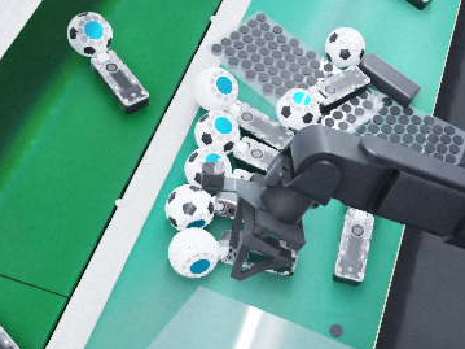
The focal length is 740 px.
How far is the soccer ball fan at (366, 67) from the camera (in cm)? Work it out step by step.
Physical size ~ 17.2 cm
Edges: (330, 35), (410, 105)
Size in the image = sqrt((410 - 330)**2 + (105 - 35)**2) = 106 px
Distance from the camera = focal length * physical size / size in the image = 740 * 17.2 / 106 = 120.1 cm
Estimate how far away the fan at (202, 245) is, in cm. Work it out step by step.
Physical size ~ 6.2 cm
Edges: (202, 229), (202, 276)
Size in the image = 276 - 229 = 47 px
Distance from the camera = focal length * physical size / size in the image = 740 * 6.2 / 47 = 97.6 cm
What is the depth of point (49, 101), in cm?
111.3
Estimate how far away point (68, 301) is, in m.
0.97
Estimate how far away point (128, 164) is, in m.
1.08
